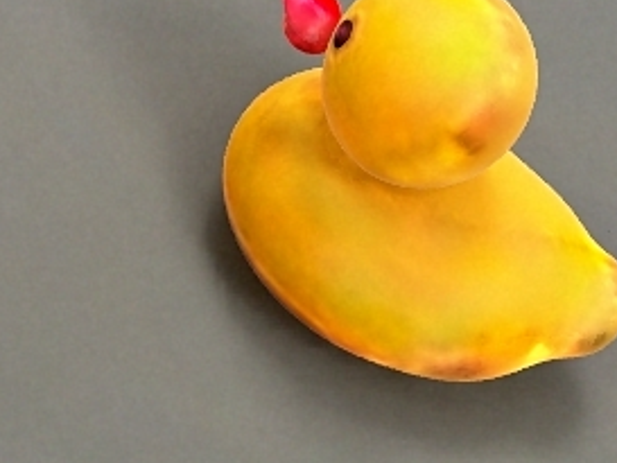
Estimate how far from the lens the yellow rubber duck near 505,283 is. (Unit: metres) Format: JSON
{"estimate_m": 0.321}
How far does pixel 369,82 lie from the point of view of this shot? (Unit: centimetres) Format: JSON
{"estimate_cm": 29.6}
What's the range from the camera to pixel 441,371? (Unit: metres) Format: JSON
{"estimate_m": 0.324}
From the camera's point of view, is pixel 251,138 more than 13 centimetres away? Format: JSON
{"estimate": true}
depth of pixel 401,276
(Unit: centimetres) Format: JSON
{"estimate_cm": 31.5}
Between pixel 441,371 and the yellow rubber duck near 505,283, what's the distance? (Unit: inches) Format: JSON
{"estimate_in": 0.8}
